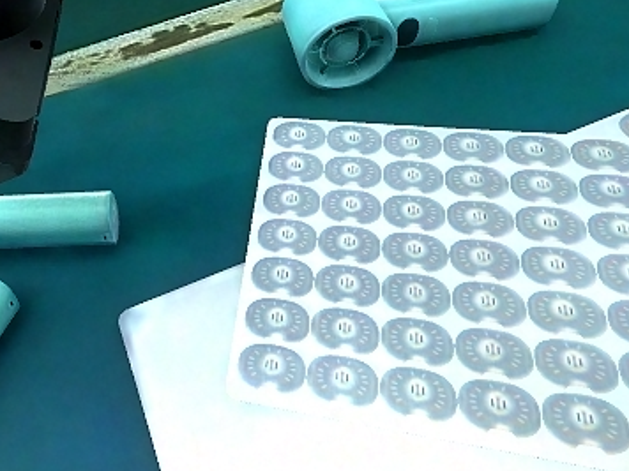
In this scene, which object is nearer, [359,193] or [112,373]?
[112,373]

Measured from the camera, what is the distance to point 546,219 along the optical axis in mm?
308

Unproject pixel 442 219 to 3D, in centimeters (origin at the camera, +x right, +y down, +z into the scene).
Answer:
(5.7, -1.0, 30.6)

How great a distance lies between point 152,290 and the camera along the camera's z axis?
0.941 ft

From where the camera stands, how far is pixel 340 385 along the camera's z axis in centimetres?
26.5

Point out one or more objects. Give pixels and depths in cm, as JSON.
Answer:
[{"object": "light blue fan", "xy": [334, 25], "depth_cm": 30.7}, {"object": "white sticker sheet", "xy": [458, 307], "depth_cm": 28.4}]

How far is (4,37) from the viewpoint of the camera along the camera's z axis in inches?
5.82

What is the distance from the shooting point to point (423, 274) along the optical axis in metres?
0.29

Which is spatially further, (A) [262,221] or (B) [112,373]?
(A) [262,221]

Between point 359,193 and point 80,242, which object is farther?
point 359,193

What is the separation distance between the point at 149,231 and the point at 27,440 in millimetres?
112

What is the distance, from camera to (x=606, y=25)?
38.0 centimetres

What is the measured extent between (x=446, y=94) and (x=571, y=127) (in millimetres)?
63

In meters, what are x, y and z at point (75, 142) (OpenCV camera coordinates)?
(-0.146, -0.056, 0.331)

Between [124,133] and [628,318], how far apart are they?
0.26 metres

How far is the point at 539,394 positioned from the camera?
26.9 centimetres

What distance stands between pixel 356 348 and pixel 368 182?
3.42 inches

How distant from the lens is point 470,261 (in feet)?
0.97
